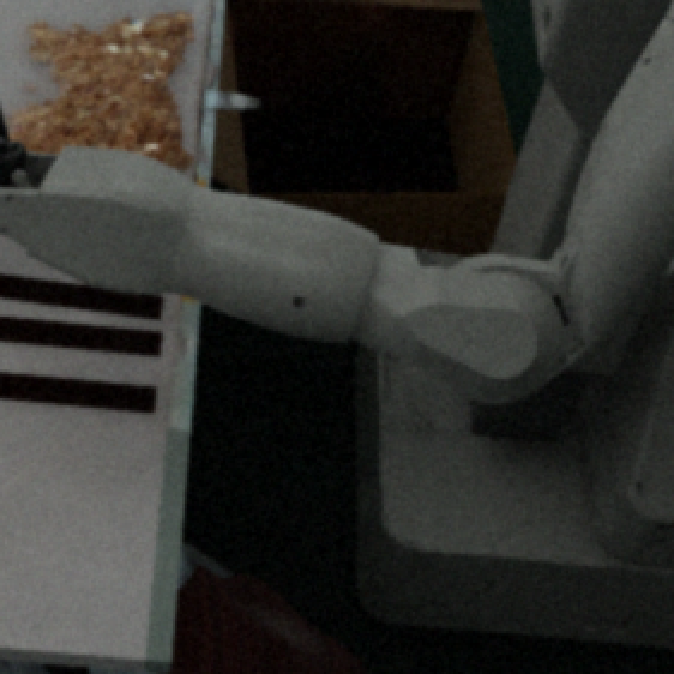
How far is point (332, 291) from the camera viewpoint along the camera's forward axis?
1197 mm

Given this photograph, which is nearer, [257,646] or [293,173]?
[257,646]

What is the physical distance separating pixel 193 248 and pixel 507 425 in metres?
0.86

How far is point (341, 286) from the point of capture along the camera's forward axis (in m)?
1.20

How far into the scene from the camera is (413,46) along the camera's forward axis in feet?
8.57

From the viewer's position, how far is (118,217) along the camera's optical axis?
3.877ft

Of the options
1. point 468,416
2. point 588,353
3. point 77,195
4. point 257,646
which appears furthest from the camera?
point 468,416

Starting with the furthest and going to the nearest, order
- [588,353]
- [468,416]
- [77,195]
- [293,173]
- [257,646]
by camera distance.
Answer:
[293,173], [468,416], [588,353], [257,646], [77,195]

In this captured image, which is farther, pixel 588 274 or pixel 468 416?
pixel 468 416

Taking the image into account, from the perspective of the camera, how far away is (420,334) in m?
1.20

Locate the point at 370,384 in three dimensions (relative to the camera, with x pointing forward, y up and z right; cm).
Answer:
(208.5, -6.7, 4.7)

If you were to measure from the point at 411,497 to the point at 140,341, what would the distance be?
63.7cm

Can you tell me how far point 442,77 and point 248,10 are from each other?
0.39 meters

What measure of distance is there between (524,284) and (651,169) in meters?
0.13

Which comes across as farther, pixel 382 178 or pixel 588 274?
pixel 382 178

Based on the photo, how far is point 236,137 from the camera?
2.24m

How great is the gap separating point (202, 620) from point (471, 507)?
0.53 m

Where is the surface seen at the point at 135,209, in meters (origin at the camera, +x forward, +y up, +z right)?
(1.179, 0.101, -0.161)

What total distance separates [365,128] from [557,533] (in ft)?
3.43

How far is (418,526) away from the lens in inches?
73.55

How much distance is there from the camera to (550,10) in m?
1.45

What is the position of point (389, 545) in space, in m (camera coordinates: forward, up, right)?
(1.868, -0.262, 0.066)

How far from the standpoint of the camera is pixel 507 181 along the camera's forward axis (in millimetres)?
2334
